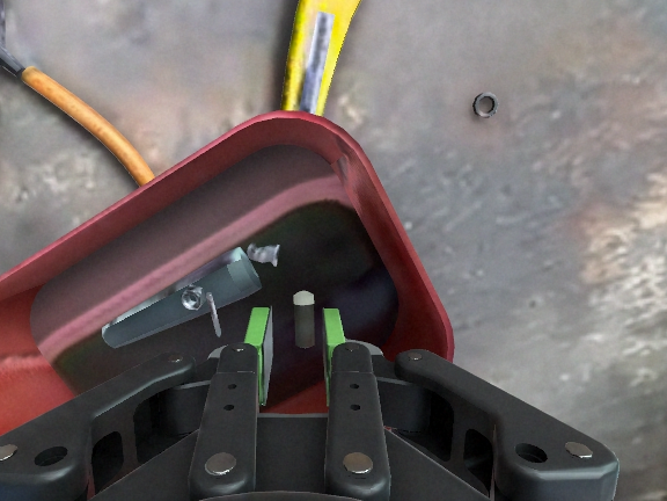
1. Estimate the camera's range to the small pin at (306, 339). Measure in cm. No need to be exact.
21 centimeters
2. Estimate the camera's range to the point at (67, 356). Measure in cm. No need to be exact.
20 centimeters
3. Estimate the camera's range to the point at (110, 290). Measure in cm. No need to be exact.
20 centimeters
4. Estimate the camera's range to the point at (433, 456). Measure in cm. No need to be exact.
12 centimeters
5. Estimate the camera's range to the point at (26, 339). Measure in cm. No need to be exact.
20 centimeters
